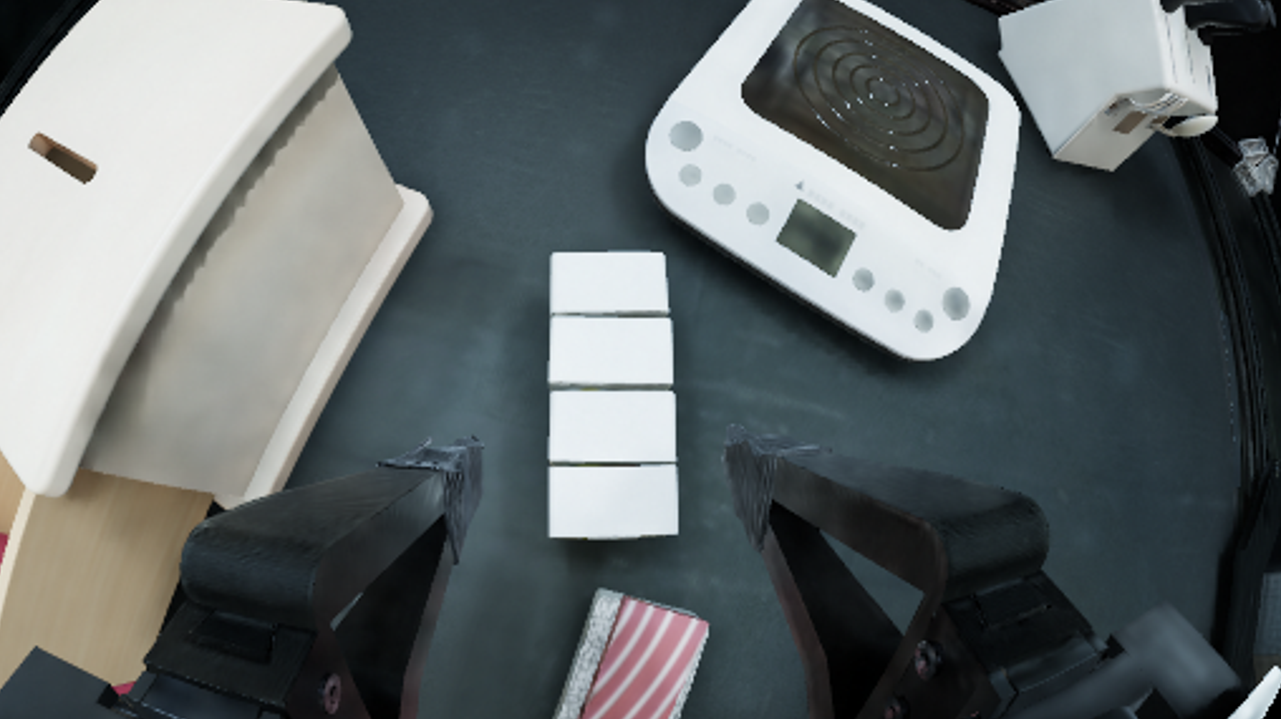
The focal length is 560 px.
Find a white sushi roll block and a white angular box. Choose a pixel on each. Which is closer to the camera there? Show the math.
White sushi roll block: pixel (603, 513), depth ≈ 14.8 cm
White angular box: pixel (1070, 69), depth ≈ 21.0 cm
Compare the depths: 14.8 < 21.0
Closer: white sushi roll block
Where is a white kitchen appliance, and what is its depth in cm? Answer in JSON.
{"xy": [790, 134], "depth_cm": 20.4}
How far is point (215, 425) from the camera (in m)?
0.15
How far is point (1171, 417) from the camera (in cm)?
18.2
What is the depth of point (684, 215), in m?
0.20
